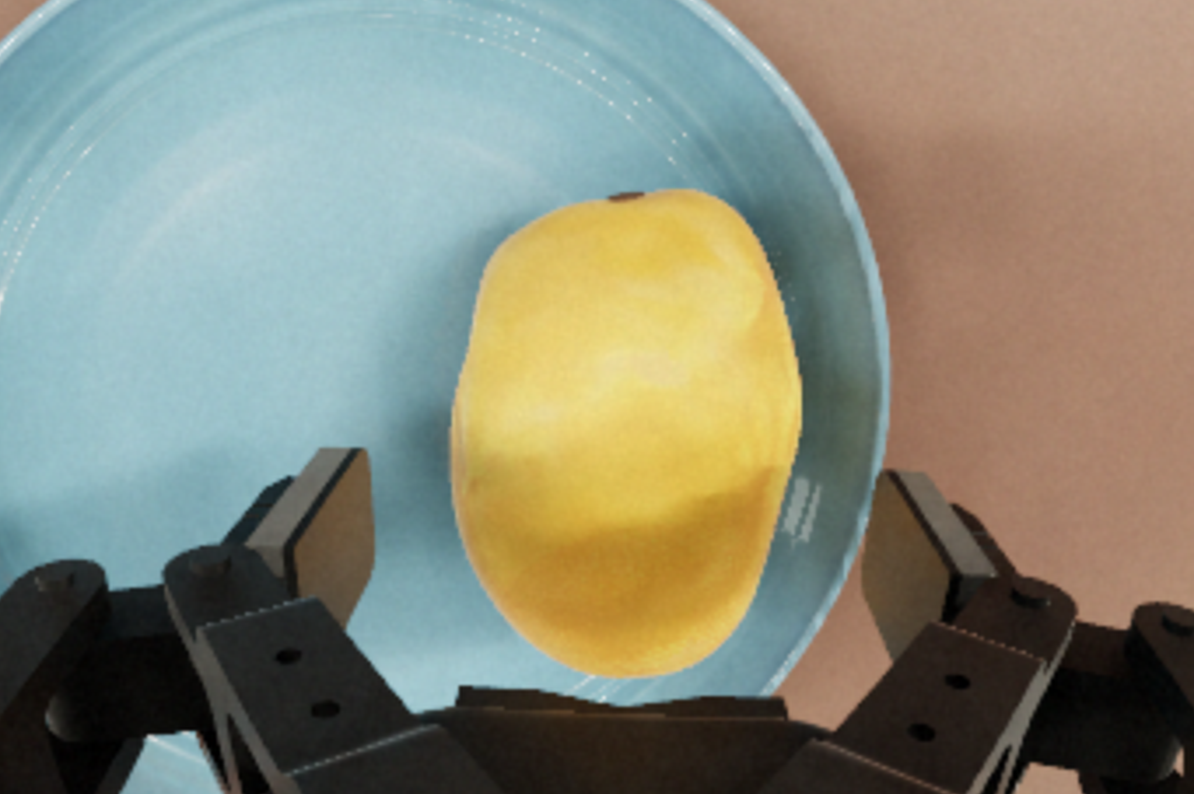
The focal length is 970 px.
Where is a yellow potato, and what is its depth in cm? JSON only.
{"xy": [670, 445], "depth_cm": 15.1}
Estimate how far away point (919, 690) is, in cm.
7.9
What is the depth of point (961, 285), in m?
0.21
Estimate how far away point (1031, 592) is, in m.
0.10
